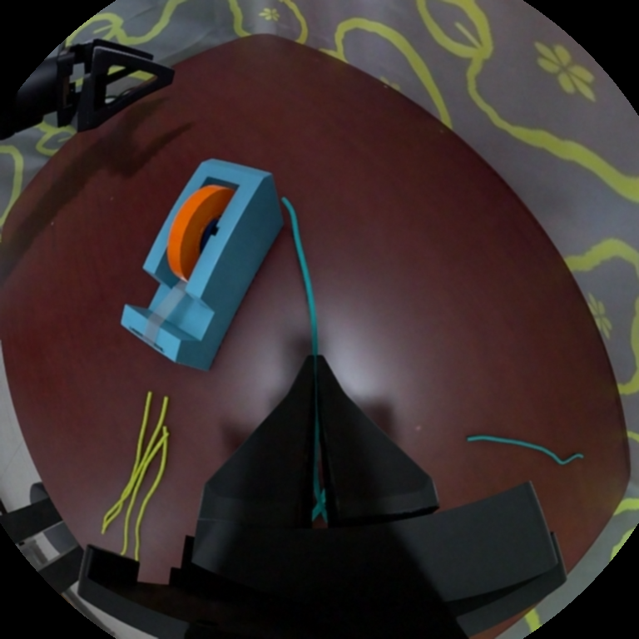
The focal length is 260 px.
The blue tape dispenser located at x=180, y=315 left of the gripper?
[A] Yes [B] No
A
